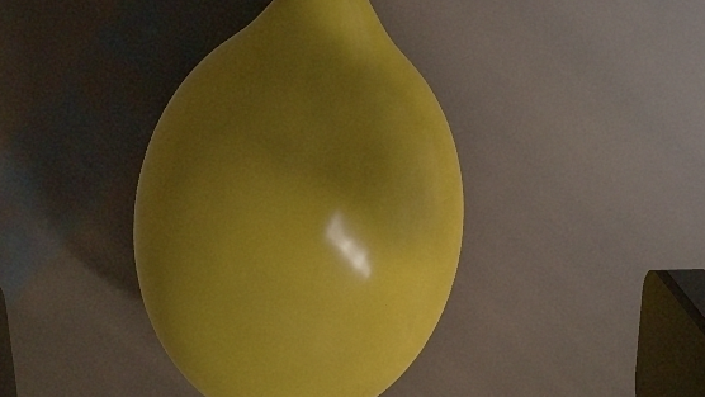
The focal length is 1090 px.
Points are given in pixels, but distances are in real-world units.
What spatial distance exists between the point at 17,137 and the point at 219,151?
7.4 centimetres

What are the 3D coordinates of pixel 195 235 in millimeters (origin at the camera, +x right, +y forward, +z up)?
(-26, 182, -6)

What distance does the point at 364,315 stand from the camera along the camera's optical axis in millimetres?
184

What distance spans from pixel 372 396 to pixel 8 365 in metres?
0.078

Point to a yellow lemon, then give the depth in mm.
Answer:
[271, 221], 177 mm

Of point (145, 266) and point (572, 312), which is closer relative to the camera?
point (145, 266)

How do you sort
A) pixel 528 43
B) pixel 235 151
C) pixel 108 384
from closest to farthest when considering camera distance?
1. pixel 235 151
2. pixel 528 43
3. pixel 108 384

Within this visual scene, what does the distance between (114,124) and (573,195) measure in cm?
10.2

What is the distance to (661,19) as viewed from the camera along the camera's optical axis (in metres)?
0.230

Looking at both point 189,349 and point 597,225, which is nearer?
point 189,349

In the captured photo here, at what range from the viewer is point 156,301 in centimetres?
19.4

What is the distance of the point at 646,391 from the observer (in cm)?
14.5

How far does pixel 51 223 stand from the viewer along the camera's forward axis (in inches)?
9.43

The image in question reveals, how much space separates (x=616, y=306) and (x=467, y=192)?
0.148 ft

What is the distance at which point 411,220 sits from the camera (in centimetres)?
18.4

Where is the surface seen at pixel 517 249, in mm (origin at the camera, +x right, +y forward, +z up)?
(37, 245, -11)

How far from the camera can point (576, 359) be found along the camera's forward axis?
10.01 inches

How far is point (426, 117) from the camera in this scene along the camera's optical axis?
7.47 inches
